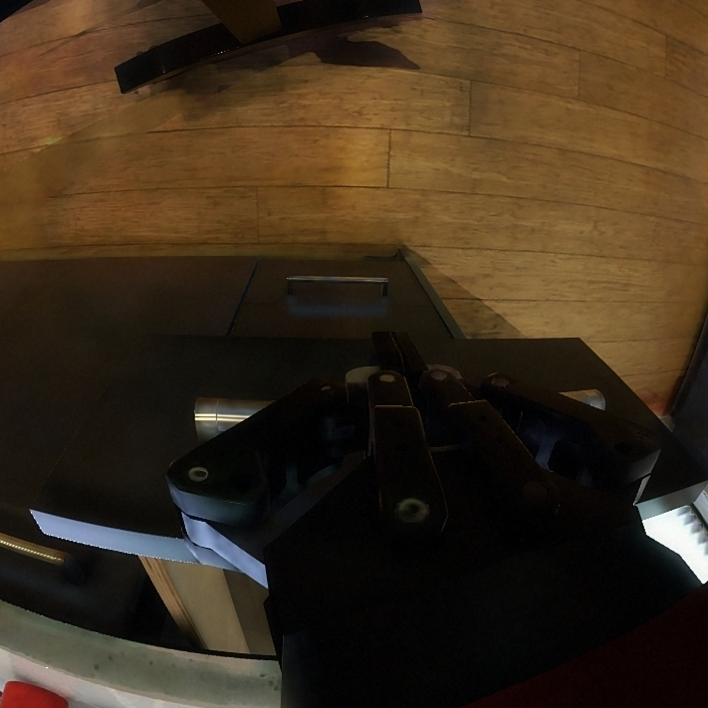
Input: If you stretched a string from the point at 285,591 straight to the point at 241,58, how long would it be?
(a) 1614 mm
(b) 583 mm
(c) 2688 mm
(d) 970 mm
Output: d
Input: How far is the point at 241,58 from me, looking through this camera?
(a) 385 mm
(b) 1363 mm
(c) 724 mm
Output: c
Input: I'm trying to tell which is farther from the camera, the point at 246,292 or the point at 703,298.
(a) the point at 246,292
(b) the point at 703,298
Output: b
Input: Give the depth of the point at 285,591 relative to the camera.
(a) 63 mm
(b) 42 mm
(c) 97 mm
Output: a
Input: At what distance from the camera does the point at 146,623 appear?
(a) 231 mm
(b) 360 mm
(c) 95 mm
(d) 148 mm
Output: a
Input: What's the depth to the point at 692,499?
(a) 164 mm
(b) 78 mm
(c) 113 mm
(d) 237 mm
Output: a
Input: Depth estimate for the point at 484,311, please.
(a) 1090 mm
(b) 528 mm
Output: a
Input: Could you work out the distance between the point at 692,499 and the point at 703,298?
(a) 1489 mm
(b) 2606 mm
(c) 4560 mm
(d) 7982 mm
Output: a
